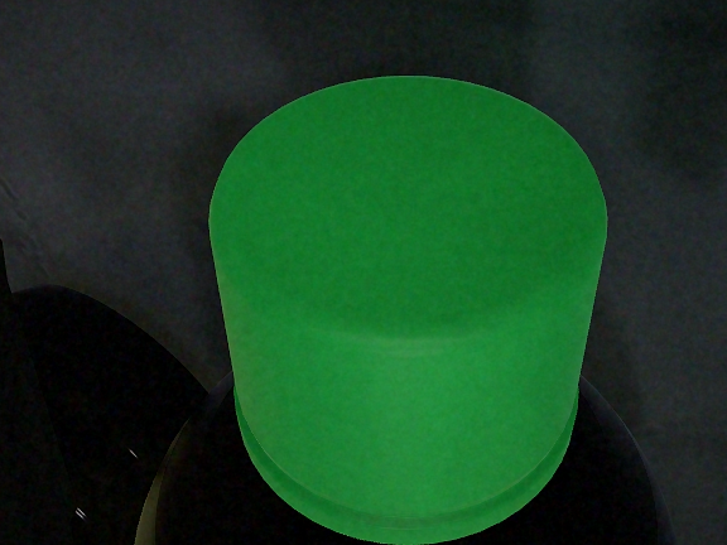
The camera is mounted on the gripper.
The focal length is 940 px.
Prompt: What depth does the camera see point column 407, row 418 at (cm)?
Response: About 6.3 cm from the camera.

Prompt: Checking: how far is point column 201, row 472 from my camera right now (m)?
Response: Maybe 0.093 m.

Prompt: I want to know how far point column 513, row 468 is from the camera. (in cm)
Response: 7.1 cm.

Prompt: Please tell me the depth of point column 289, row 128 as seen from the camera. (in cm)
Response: 7.1 cm or so.

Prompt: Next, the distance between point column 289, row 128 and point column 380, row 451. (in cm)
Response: 2.5 cm

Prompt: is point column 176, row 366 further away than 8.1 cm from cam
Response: yes

